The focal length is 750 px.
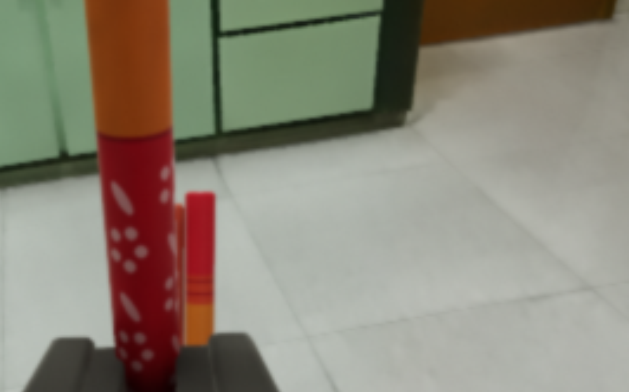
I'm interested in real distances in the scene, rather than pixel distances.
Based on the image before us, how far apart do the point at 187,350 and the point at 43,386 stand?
0.015m

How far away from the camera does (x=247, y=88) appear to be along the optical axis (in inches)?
67.06

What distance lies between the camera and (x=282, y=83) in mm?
1730

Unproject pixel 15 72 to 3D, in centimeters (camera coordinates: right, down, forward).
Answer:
(-61.2, -26.0, 148.6)

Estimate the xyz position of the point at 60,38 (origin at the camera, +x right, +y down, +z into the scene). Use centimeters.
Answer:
(-51.5, -32.4, 149.3)

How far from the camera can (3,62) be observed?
1468mm

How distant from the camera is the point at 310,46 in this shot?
67.47 inches

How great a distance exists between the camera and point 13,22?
1.442 metres

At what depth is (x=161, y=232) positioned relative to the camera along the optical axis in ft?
0.193

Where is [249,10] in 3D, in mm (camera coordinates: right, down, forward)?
(-142, -387, 1622)

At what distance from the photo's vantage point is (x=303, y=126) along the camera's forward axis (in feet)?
5.953

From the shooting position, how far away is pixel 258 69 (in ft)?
5.555

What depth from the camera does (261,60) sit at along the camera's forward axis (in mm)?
1685
